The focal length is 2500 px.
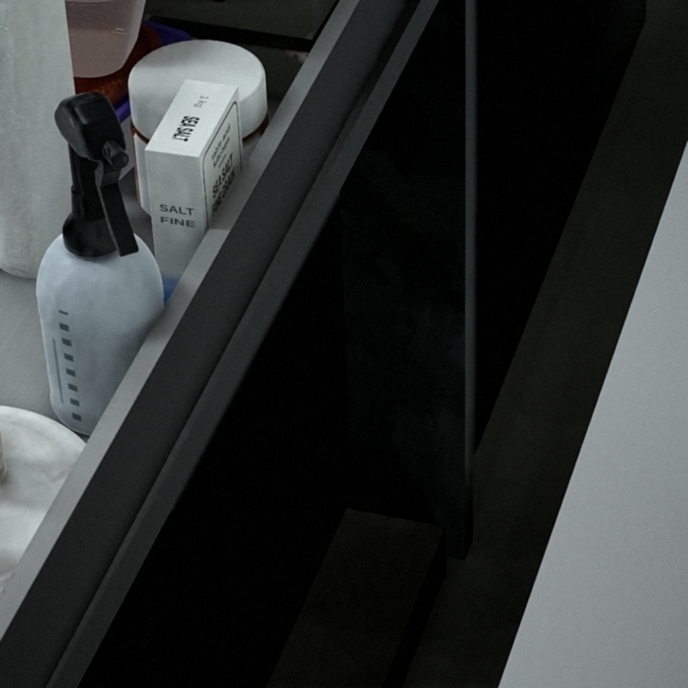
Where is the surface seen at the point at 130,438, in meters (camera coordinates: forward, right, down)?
(1.826, -0.156, 0.069)

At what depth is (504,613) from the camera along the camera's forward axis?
10.016 ft

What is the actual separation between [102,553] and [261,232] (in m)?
0.37

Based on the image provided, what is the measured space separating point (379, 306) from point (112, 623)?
739mm

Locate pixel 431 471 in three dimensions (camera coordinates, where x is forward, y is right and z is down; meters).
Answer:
(3.047, 0.106, 0.156)

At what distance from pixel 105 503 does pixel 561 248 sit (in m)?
1.90

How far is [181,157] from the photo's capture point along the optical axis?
1945 mm

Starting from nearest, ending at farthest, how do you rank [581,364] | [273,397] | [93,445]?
[93,445] < [273,397] < [581,364]

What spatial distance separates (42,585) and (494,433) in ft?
5.44

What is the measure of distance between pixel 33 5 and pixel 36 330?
10.79 inches

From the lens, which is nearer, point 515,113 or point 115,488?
point 115,488

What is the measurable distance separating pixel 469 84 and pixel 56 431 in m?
0.92

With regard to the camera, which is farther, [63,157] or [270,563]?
[270,563]

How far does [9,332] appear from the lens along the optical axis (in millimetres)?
2047

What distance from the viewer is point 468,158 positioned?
2751mm

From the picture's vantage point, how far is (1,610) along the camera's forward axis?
1663 mm

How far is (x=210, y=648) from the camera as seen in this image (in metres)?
2.60

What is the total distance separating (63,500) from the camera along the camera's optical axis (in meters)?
1.75

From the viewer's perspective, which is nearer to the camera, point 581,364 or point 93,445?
point 93,445

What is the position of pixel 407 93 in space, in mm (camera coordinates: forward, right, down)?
(2704, 69, -271)

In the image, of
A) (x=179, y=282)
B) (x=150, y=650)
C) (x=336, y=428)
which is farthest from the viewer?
(x=336, y=428)

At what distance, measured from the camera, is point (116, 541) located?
6.021 feet

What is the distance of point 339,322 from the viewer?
2.88 m
